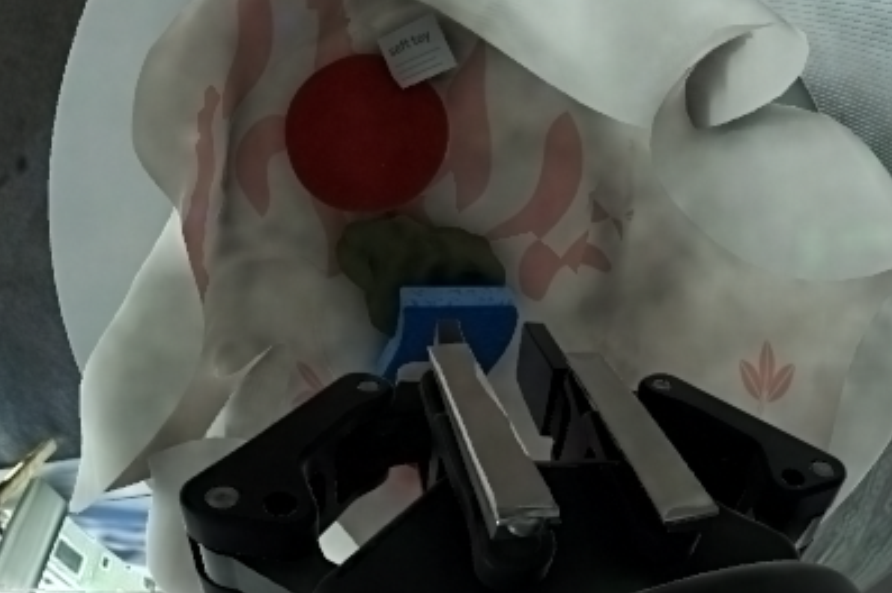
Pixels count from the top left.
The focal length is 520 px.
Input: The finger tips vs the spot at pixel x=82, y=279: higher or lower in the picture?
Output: lower
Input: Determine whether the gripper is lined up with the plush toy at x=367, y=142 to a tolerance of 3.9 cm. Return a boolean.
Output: false
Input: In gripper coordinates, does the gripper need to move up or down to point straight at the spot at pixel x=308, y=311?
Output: down
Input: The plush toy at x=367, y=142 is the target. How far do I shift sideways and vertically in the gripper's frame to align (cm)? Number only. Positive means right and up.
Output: (-4.2, 6.4)
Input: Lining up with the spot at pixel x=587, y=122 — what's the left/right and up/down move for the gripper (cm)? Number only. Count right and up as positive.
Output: (6.8, 7.4)
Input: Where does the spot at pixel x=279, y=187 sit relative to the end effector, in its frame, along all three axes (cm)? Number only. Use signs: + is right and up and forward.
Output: (-9.2, 3.8, 11.3)
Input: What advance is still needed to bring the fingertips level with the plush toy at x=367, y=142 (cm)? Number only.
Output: 5.1
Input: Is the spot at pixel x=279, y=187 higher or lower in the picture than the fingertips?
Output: higher
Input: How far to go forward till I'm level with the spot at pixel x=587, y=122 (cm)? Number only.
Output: 10.5
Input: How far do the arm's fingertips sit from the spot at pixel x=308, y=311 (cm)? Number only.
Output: 16.3
